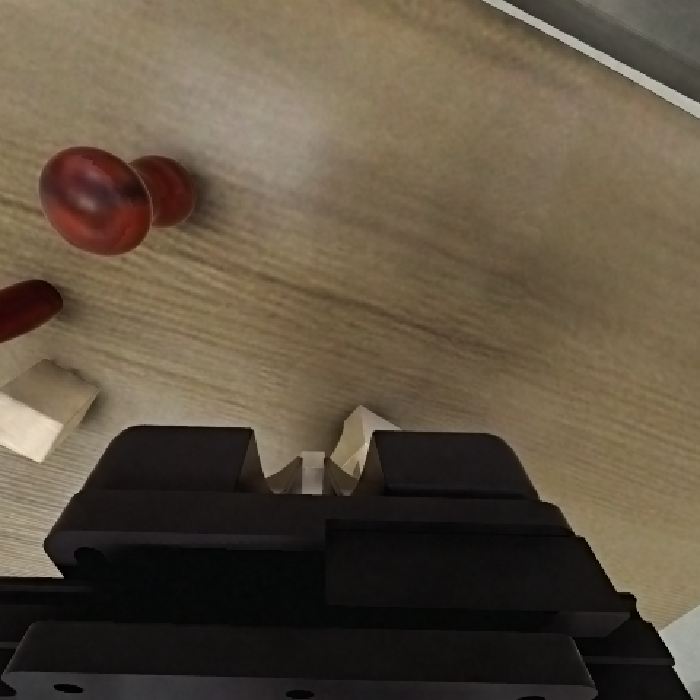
How far must you still advance to be level with the light wooden cube @ (60, 397) in metres? Use a full sentence.
Projected onto the approach axis, the distance from the fingertips to the light wooden cube @ (60, 397) comes to 0.019 m.
left or right to line up w/ the light wooden cube @ (60, 397)? Use a full sentence.
The light wooden cube @ (60, 397) lies to the gripper's left.
